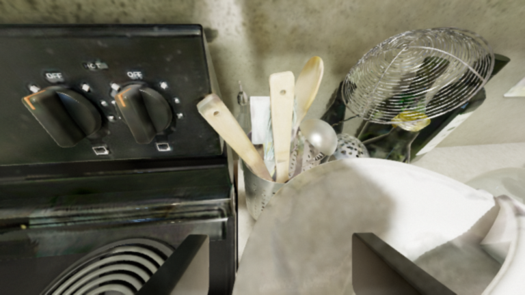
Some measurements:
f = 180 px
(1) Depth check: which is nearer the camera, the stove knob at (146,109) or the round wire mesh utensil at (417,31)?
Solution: The stove knob.
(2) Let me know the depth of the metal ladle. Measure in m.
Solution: Approx. 0.217 m.
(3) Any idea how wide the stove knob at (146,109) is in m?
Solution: Approx. 0.050 m.
